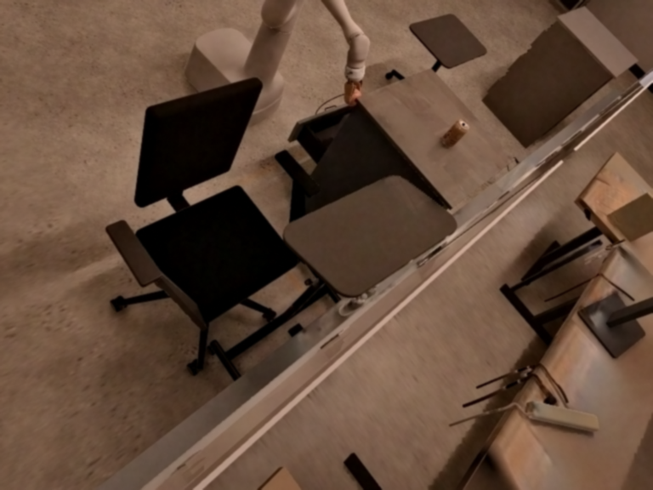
Prompt: Range to the orange patterned can at (x=460, y=127)? No need to be exact.
Response: About 6ft.

Prompt: Check whether the distance from the camera to point (x=238, y=354) exceeds 3ft.
Response: Yes.

Prompt: How far would I have to move to get from the office chair at (x=201, y=136) to the power strip at (x=584, y=424) in a straight line? No need to be exact.
Response: I get 6ft.

Prompt: Compare the office chair at (x=201, y=136) with point (x=645, y=210): which one is closer to the camera?
Response: The office chair at (x=201, y=136) is nearer the lens.

Prompt: What's the depth to the small side table at (x=343, y=230)? No need to be exact.
Response: Depth: 5ft.

Prompt: Does point (x=182, y=149) appear closer to the camera than the brown rectangular panel at (x=629, y=215) in this picture?
Response: Yes.

Prompt: I'd like the distance from the camera to point (x=235, y=98). No need to be exact.
Response: Looks like 5ft.

Prompt: Based on this photo, what's the distance between the small side table at (x=343, y=230) and the brown rectangular panel at (x=629, y=215)? No need to be exact.
Response: Just about 6ft.

